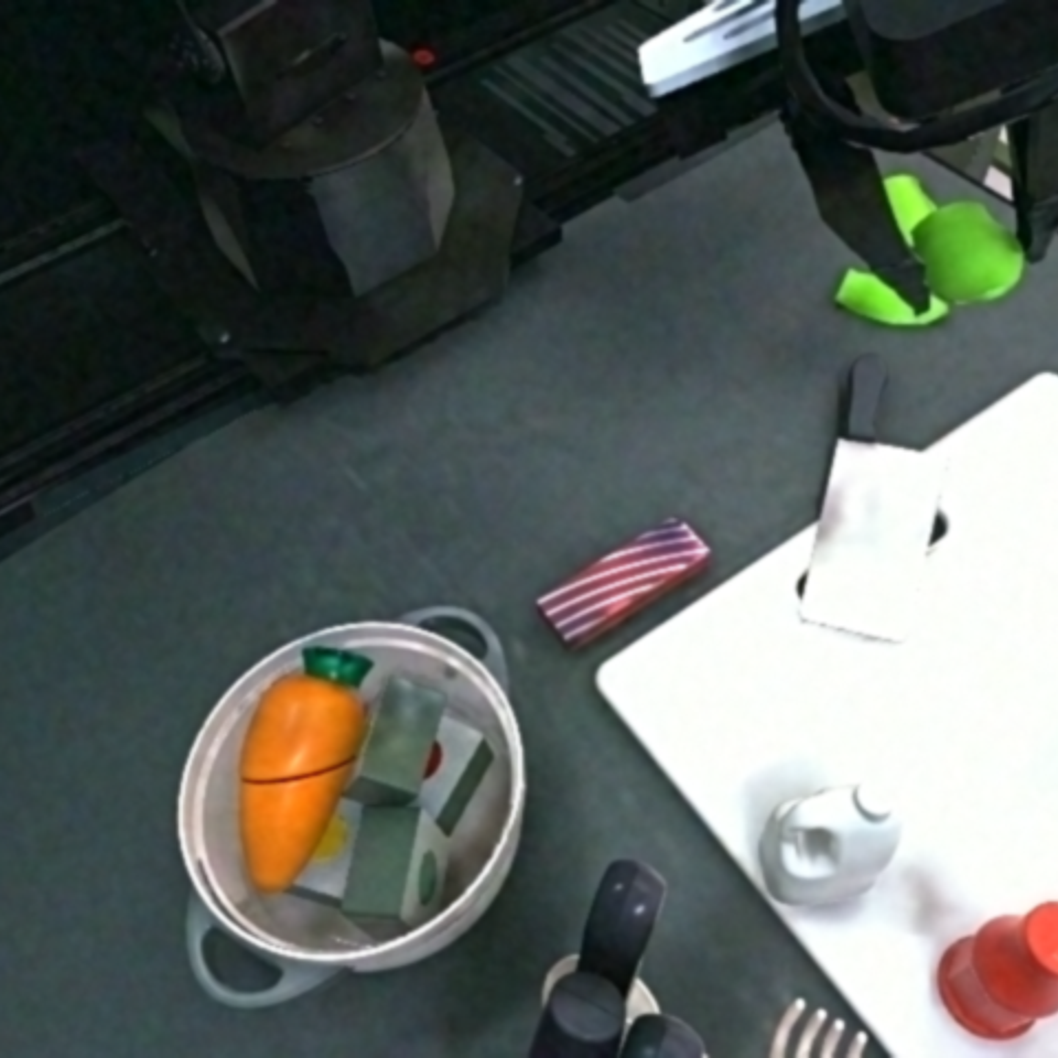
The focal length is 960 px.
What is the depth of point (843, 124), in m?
0.189
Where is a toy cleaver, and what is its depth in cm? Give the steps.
Position in the image: (860, 576)
Edge pixels: (826, 486), (936, 508)
Apparent span = sqrt((936 - 826)^2 + (508 - 486)^2) = 112 px
Real span ≈ 4.8 cm
Depth = focal length * real span / apparent span = 960 * 4.8 / 112 = 41.1 cm
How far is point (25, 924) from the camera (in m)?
0.363
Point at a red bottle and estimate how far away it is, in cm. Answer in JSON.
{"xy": [997, 995], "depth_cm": 28.1}
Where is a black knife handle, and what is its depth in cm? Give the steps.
Position in the image: (609, 924)
Edge pixels: (588, 918), (650, 939)
Apparent span = sqrt((650 - 588)^2 + (939 - 918)^2) = 65 px
Real span ≈ 1.4 cm
Depth = focal length * real span / apparent span = 960 * 1.4 / 65 = 20.7 cm
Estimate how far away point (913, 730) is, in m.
0.374
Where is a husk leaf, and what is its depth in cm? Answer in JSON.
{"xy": [948, 232], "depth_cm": 33.8}
